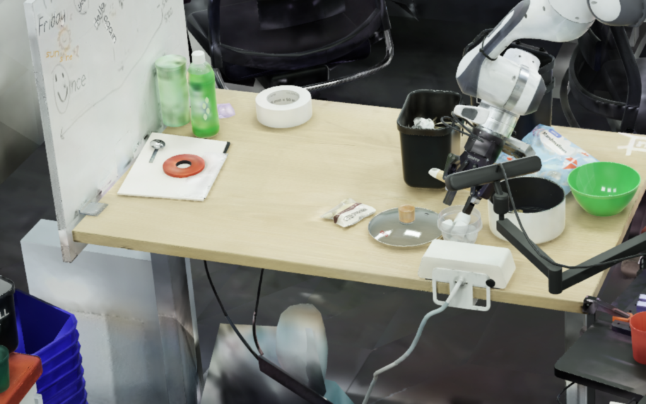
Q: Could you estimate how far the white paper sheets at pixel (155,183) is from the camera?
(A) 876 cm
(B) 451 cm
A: B
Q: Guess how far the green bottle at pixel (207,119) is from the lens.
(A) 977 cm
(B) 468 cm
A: B
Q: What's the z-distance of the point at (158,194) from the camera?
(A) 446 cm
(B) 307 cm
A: A
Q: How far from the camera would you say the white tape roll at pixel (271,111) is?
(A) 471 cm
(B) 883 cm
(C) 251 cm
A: A
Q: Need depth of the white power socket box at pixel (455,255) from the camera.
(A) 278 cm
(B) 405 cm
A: B
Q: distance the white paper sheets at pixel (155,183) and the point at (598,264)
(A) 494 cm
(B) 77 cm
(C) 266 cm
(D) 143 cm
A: D
